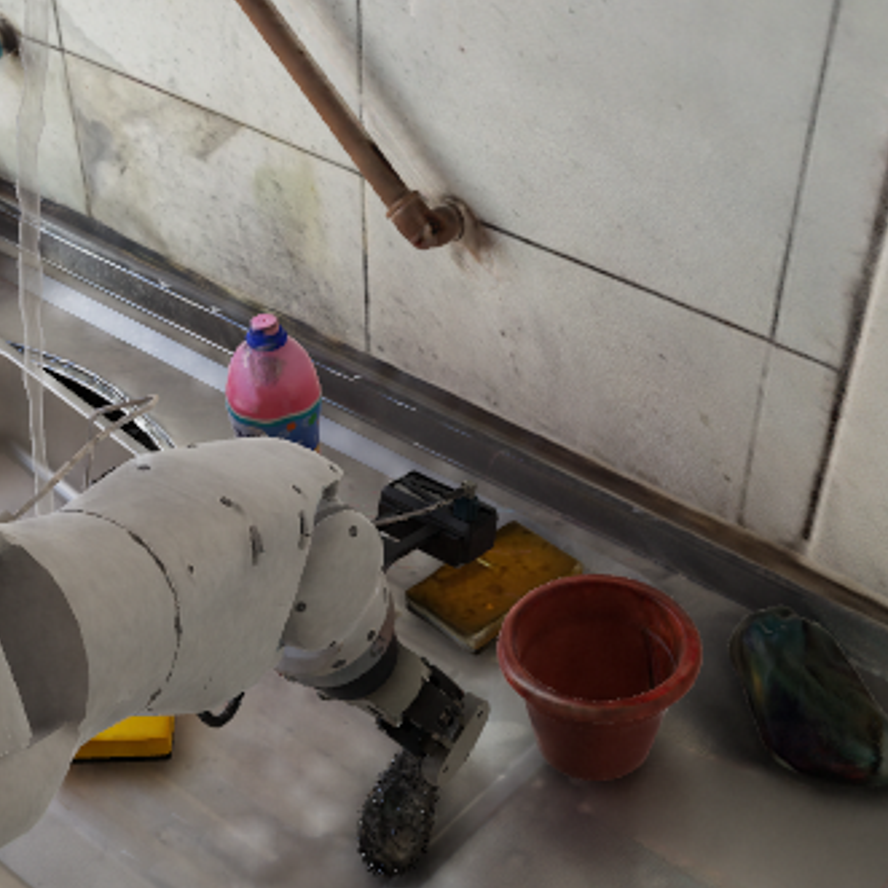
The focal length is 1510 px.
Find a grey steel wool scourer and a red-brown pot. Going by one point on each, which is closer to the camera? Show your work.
Grey steel wool scourer: at (379, 835), depth: about 94.4 cm
Red-brown pot: at (588, 690), depth: about 103.9 cm
Compare the depths: 94.4 < 103.9
Answer: grey steel wool scourer
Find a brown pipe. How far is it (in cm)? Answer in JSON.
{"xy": [9, 36], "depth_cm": 138.2}
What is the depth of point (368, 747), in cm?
103.2
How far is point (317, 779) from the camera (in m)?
1.01
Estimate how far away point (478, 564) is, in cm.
113.5
